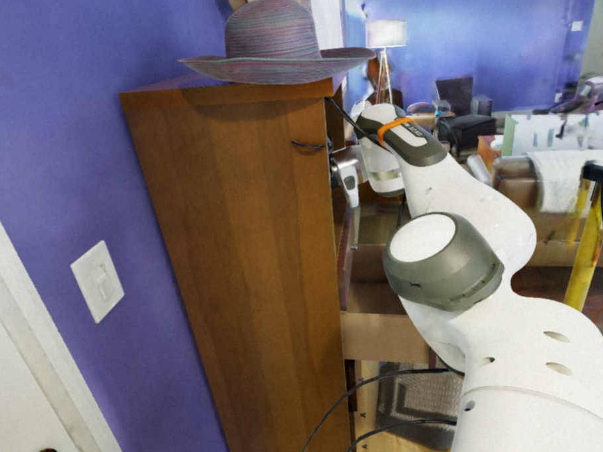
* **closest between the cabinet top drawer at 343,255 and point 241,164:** point 241,164
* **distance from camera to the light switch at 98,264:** 67 cm
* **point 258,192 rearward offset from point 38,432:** 18 cm
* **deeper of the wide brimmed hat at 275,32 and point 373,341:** point 373,341
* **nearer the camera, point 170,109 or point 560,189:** point 170,109
